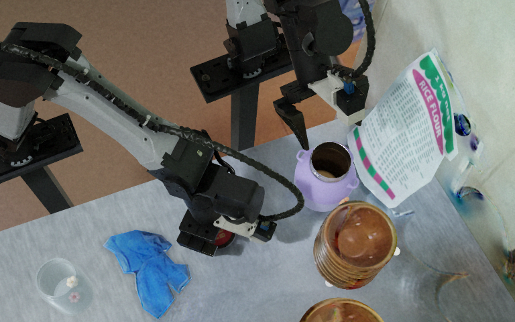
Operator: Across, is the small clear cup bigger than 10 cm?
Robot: No.
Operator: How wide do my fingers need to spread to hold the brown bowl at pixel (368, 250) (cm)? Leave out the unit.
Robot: 11.5
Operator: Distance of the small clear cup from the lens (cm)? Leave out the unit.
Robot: 94.1
